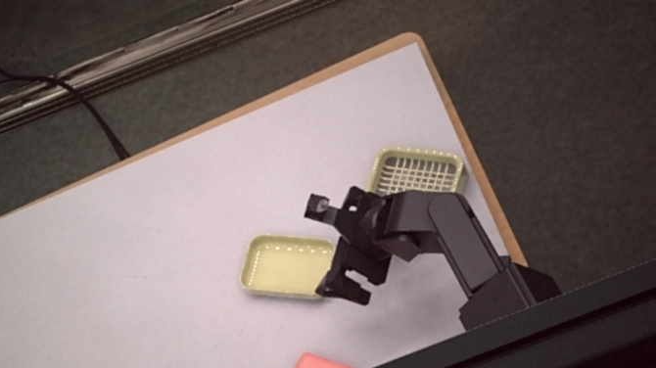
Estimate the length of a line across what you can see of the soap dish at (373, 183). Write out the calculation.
Actual size ≈ 12.9 cm
Opposite edges: (371, 169), (468, 171)
Apparent size = sqrt((468 - 371)^2 + (171 - 169)^2) = 97 px
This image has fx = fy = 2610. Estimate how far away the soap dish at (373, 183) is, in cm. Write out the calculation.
Depth = focal length * actual size / apparent size = 2610 * 12.9 / 97 = 347.1 cm
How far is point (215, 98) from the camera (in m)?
4.439
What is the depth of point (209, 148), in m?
3.578
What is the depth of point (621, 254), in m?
4.070
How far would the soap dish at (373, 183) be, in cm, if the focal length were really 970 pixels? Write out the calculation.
Depth = focal length * actual size / apparent size = 970 * 12.9 / 97 = 129.0 cm
